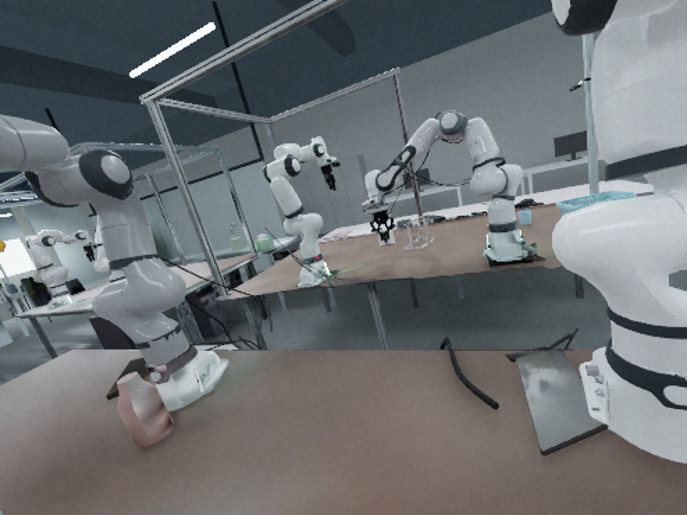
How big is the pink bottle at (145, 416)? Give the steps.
Physical size ≈ 18.7 cm
Endpoints: (125, 375), (158, 442)
Apparent size = √((158 − 125)² + (442 − 375)²) = 75 px
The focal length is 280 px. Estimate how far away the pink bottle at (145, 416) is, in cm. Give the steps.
Depth = focal length × physical size / apparent size = 280 × 18.7 / 75 = 69.8 cm
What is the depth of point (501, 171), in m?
1.223
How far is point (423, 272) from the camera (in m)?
1.400
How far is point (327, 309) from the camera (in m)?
2.973
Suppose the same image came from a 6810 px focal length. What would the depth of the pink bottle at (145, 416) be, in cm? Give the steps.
Depth = focal length × physical size / apparent size = 6810 × 18.7 / 75 = 1698.0 cm
